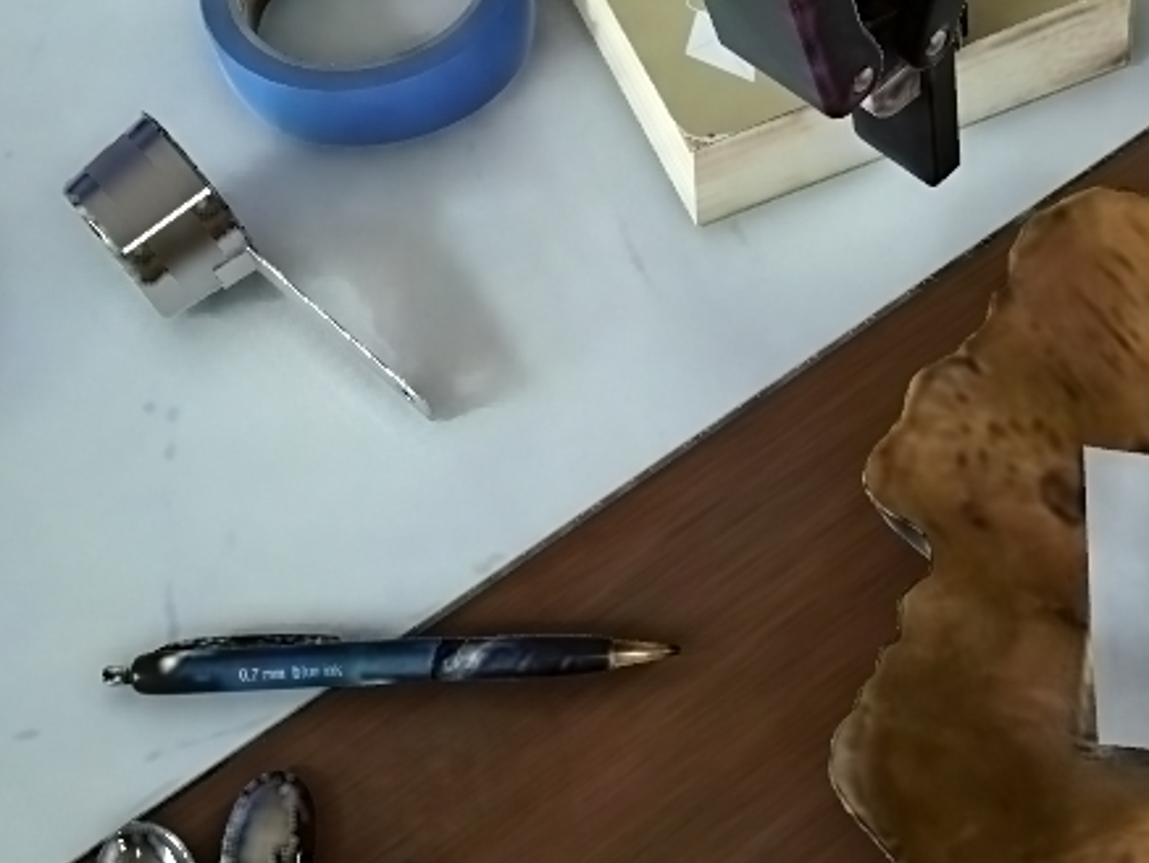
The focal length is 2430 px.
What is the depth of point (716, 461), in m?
0.640
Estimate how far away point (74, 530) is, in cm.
63.1
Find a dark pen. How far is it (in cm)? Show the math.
Location: (550, 653)
Edge pixels: (102, 670), (656, 644)
Apparent size = sqrt((656 - 102)^2 + (670 - 644)^2) = 555 px
Real size ≈ 13.6 cm
Depth = focal length * real size / apparent size = 2430 * 13.6 / 555 = 59.5 cm
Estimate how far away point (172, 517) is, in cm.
63.3
